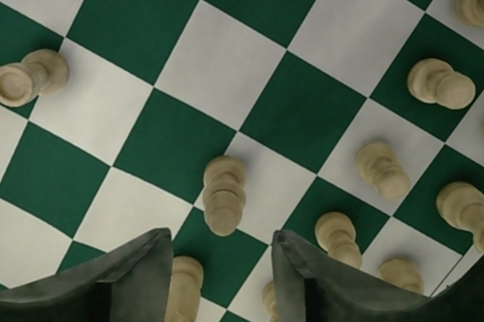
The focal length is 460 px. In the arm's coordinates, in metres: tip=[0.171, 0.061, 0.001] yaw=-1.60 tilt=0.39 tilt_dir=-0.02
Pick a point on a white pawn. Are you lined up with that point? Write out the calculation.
White pawn: at (458, 88)
Where the gripper would land: (223, 162)
Offset right in the image ≈ 0.076 m
Offset up in the image ≈ 0.033 m
Image right, in the arm's axes = (cos(yaw), sin(yaw)) = (cos(-1.60), sin(-1.60)) = (-0.029, -1.000)
Image up, in the arm's axes = (-sin(yaw), cos(yaw)) = (1.000, -0.029)
Move = offset right × image right + offset up × image up = 0.076 × (-0.029, -1.000) + 0.033 × (1.000, -0.029) = (0.031, -0.077) m
New position = tip + move = (0.171, 0.061) + (0.031, -0.077) = (0.202, -0.016) m
Length of the move = √(0.031² + (-0.077)²) = 0.083 m
Lined up (within 0.02 m)? 0.083 ≥ 0.02, so no
